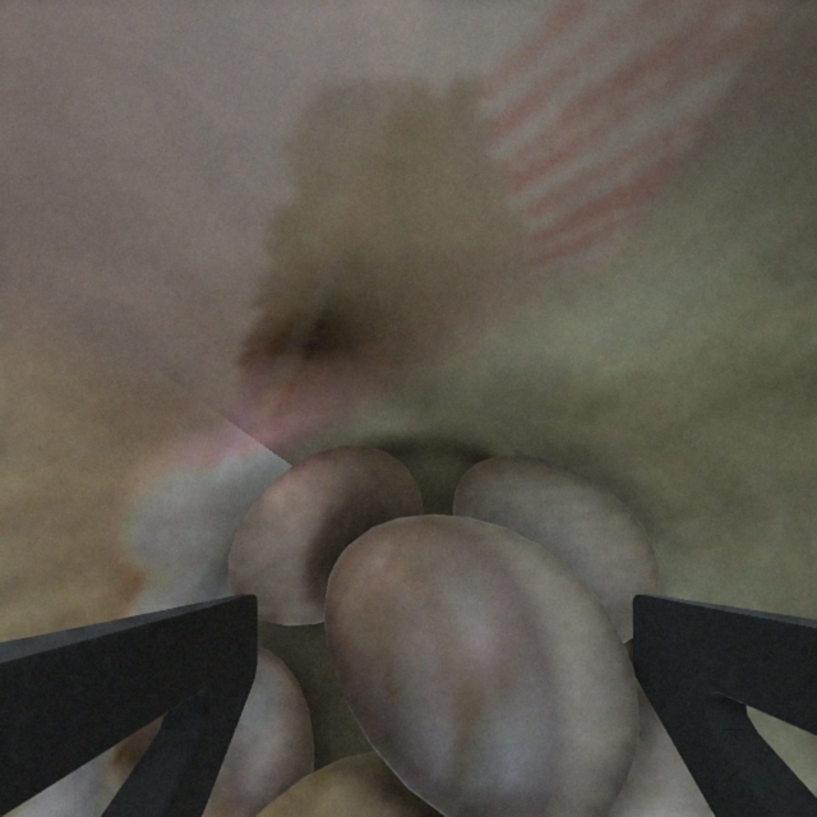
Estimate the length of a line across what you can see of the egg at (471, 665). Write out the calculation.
True size ≈ 4.4 cm
Opposite edges: (333, 665), (632, 665)
Size in pixels = 632 - 333 = 299 px
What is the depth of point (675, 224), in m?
0.042
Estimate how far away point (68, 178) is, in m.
0.036
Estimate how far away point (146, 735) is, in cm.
6.9
